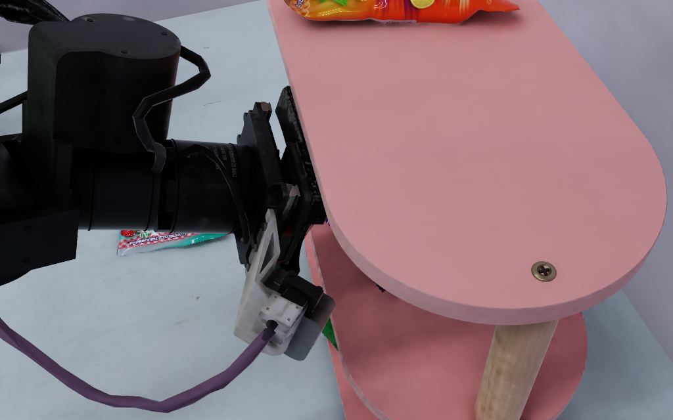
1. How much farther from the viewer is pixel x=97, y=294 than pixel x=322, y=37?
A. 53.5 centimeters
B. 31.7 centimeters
B. 31.7 centimeters
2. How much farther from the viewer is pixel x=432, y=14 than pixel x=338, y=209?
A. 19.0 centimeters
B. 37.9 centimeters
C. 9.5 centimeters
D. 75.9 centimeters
C. 9.5 centimeters
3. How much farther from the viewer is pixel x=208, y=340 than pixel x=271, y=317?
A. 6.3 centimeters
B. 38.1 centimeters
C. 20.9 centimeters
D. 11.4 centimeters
B. 38.1 centimeters
